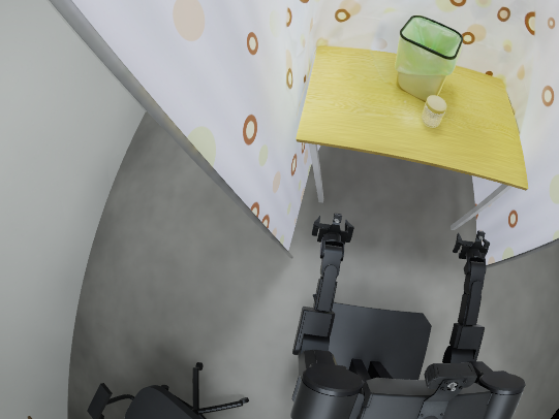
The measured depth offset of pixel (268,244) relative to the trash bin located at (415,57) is 3 ft.
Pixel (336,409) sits 1 ft from the camera.
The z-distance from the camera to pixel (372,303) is 4 ft.
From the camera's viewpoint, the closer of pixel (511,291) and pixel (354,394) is pixel (354,394).
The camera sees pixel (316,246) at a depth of 5 ft.
